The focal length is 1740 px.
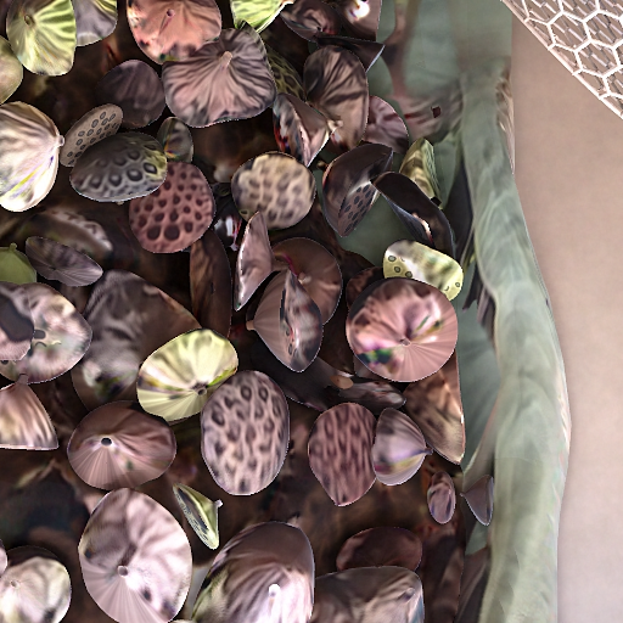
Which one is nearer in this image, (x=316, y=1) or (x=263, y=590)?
(x=263, y=590)

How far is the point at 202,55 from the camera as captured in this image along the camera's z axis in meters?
1.95

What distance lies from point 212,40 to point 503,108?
1.165ft

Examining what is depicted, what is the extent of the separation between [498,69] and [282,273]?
1.286ft

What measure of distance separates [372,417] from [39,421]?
0.37 metres

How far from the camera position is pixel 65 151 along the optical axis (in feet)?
6.24

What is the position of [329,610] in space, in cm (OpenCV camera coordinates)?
(1.9, 32.3, 188.1)

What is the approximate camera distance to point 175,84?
1.95 metres

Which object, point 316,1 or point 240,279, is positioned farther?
point 316,1

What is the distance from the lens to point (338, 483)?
1.90 metres

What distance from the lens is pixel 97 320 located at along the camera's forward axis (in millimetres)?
1898

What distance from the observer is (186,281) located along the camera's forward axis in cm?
200.7

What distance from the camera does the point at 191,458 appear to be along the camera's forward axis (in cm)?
191.6

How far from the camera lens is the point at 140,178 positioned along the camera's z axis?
1.89m

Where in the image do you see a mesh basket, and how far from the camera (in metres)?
[554, 18], 1.461 metres

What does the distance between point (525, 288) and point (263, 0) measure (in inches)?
17.82

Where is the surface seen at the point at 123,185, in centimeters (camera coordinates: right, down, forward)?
(-20.3, -13.6, 187.7)

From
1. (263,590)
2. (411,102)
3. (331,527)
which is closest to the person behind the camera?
(263,590)
